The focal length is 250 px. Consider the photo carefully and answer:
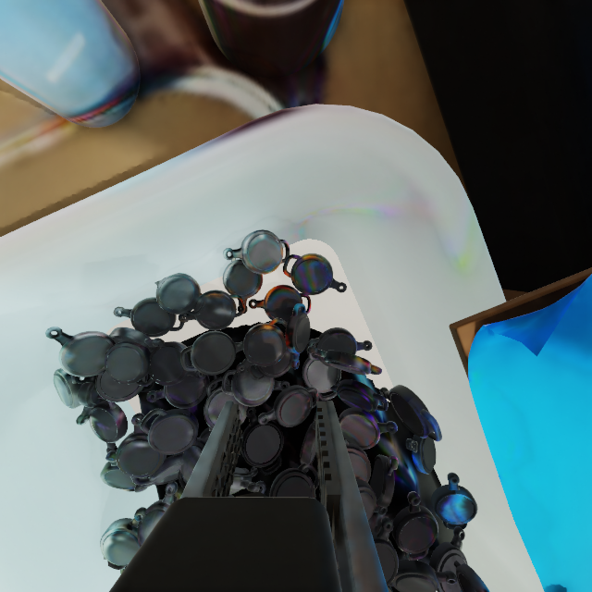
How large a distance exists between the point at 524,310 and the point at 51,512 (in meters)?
0.24

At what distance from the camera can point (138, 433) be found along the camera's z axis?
0.454 ft

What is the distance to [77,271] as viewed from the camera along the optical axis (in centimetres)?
10.6

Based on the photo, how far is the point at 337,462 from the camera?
3.15 inches

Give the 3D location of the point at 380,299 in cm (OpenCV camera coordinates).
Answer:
(5.4, 0.2, 15.6)

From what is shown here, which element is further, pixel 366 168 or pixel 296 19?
pixel 296 19

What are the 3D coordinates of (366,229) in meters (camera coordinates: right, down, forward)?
(0.038, -0.036, 0.133)

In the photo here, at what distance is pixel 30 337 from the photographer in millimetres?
138

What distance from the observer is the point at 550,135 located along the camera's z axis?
10.0 centimetres

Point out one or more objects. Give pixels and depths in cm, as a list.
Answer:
- small dark disc [302, 335]: 15.3 cm
- small black disc [131, 351]: 14.4 cm

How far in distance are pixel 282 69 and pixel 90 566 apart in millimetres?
305

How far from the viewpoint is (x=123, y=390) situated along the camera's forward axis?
147mm

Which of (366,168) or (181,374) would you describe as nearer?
(366,168)

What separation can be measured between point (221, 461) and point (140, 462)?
9.0 centimetres

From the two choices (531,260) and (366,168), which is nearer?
(366,168)

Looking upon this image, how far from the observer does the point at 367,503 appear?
0.14 meters

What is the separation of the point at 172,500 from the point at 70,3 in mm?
250

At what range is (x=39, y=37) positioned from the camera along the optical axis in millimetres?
104
